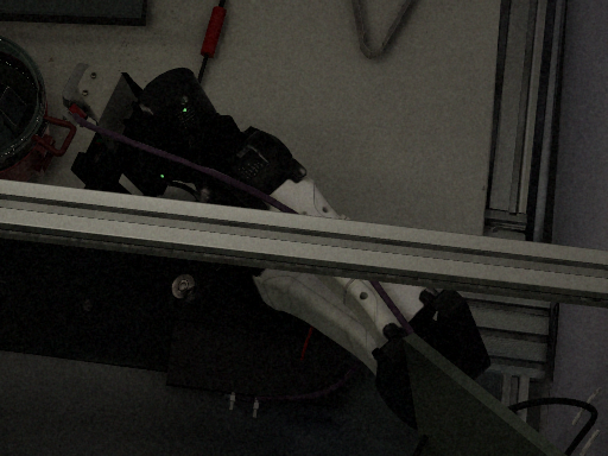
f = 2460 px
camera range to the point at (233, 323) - 2.57 m
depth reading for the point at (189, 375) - 2.55 m
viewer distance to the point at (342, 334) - 2.36 m
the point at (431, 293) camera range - 2.24 m
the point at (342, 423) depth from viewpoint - 2.56 m
